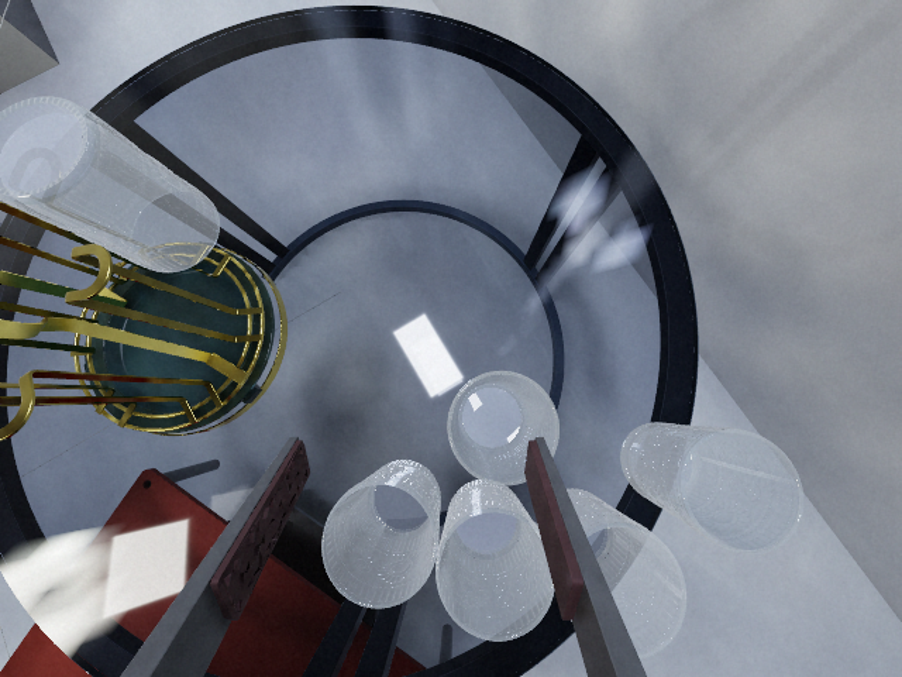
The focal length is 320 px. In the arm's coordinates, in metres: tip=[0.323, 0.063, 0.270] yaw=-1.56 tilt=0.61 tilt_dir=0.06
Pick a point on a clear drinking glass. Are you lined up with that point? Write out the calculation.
Clear drinking glass: pixel (493, 425)
Where the gripper would land if lowered straight down: (442, 420)
Offset right in the image ≈ 0.050 m
Offset up in the image ≈ -0.005 m
Image right, in the arm's axes = (cos(yaw), sin(yaw)) = (cos(-1.56), sin(-1.56)) = (0.011, -1.000)
Image up, in the arm's axes = (-sin(yaw), cos(yaw)) = (1.000, 0.011)
Move = offset right × image right + offset up × image up = 0.050 × (0.011, -1.000) + (-0.005) × (1.000, 0.011) = (-0.004, -0.050) m
Goal = tip + move = (0.323, 0.063) + (-0.004, -0.050) = (0.319, 0.013) m
Length of the move = √((-0.004)² + (-0.050)²) = 0.050 m
Lined up (within 0.02 m)? 0.050 ≥ 0.02, so no
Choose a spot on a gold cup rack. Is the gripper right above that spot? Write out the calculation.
Gold cup rack: pixel (158, 358)
Where the gripper would land if lowered straight down: (442, 420)
Offset right in the image ≈ -0.291 m
Offset up in the image ≈ 0.060 m
Image right, in the arm's axes = (cos(yaw), sin(yaw)) = (cos(-1.56), sin(-1.56)) = (0.011, -1.000)
Image up, in the arm's axes = (-sin(yaw), cos(yaw)) = (1.000, 0.011)
Move = offset right × image right + offset up × image up = -0.291 × (0.011, -1.000) + 0.060 × (1.000, 0.011) = (0.057, 0.292) m
Goal = tip + move = (0.323, 0.063) + (0.057, 0.292) = (0.380, 0.355) m
Length of the move = √(0.057² + 0.292²) = 0.298 m
Lined up (within 0.02 m)? 0.298 ≥ 0.02, so no
